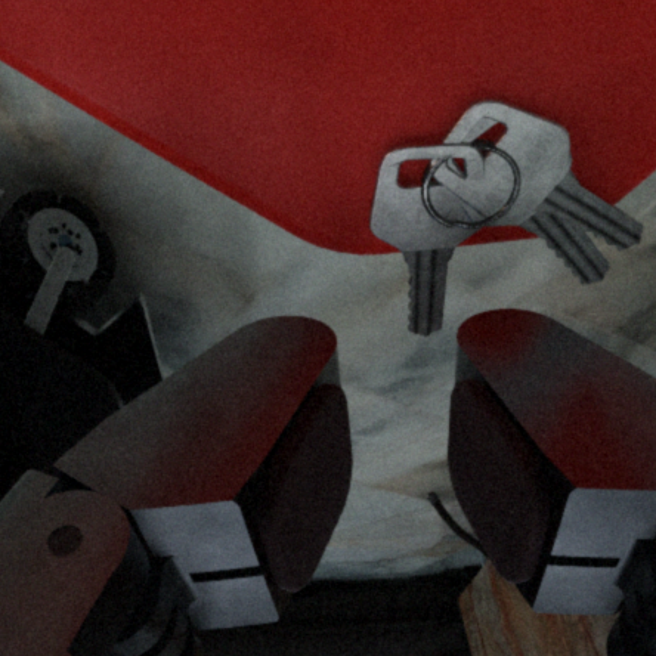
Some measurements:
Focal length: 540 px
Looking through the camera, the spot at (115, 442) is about 0.075 m away.
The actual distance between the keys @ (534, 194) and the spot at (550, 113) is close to 0.016 m.
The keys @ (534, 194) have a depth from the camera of 0.088 m.
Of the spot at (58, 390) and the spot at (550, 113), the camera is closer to the spot at (550, 113).
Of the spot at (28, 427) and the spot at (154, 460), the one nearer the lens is the spot at (154, 460).
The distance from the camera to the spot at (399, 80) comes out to 0.074 m.
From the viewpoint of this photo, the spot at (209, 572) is 0.075 m away.
